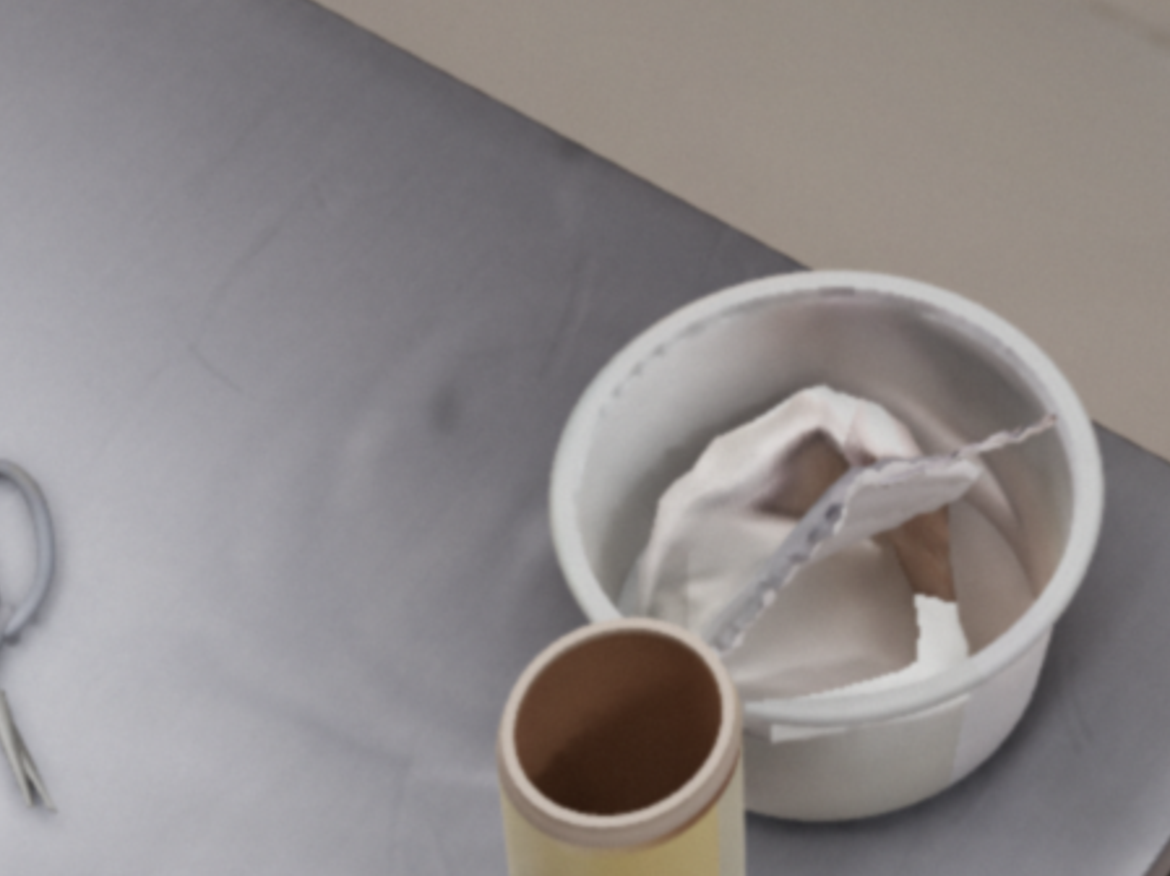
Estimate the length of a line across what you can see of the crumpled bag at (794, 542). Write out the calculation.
True size ≈ 13.7 cm
Edge pixels: (659, 500), (956, 593)
Size in pixels = √((956 − 659)² + (593 − 500)²) = 311 px
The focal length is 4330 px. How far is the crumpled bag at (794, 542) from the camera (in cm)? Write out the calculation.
Distance = focal length × true size / size in pixels = 4330 × 13.7 / 311 = 190.7 cm
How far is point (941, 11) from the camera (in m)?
3.26
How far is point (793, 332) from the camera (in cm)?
194.9
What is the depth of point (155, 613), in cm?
198.5
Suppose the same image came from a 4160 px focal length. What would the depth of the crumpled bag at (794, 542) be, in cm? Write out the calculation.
Distance = focal length × true size / size in pixels = 4160 × 13.7 / 311 = 183.3 cm
